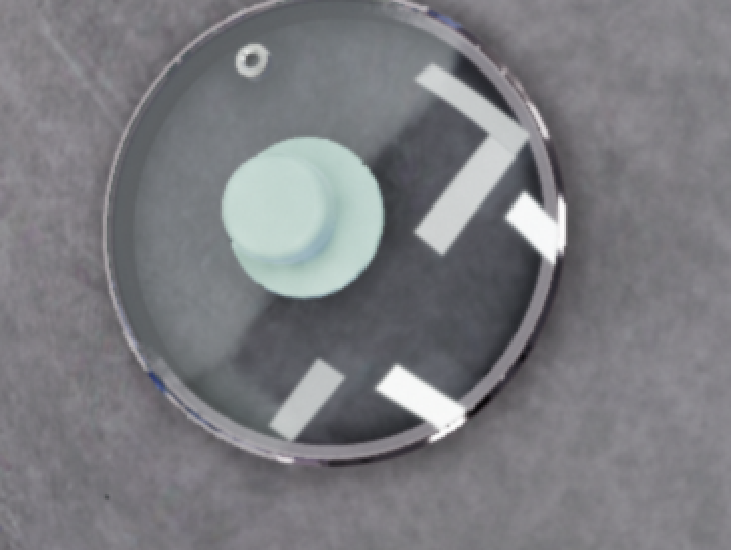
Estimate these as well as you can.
[request] Does the clear lid seen at (305,224) appear deeper in the image than the spot at pixel (341,484)?
[reply] No
[request] Along the viewing direction, how far away is the spot at pixel (576,289)?
[reply] 22.5cm
[request] How much deeper does the spot at pixel (154,37) sit in the image than the spot at pixel (729,21)?
[reply] 4.7cm
[request] Less than 49cm from the camera: is that where the spot at pixel (234,222) is?
[reply] Yes
[request] Distance of the spot at pixel (663,486) from the lens?
[reply] 21.5cm
[request] Calculate the distance from the clear lid seen at (305,224) to the spot at pixel (663,486).
[reply] 13.7cm
